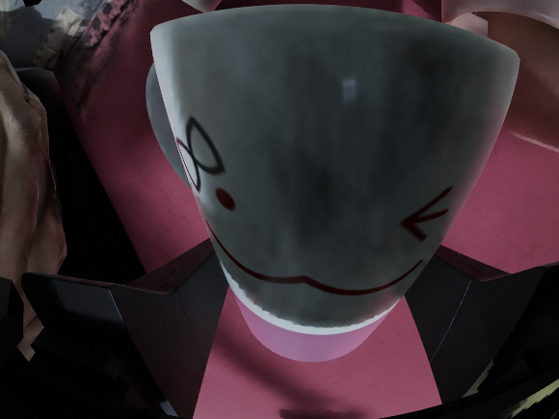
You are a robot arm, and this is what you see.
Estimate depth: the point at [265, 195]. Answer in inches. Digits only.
1.5
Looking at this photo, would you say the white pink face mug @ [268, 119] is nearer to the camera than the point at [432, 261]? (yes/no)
yes
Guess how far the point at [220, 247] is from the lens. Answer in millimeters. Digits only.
61
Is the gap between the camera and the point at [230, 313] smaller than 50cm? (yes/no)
yes
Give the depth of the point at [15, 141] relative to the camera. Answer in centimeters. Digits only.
8.6
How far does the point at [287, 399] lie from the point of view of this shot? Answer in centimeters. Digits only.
28.1
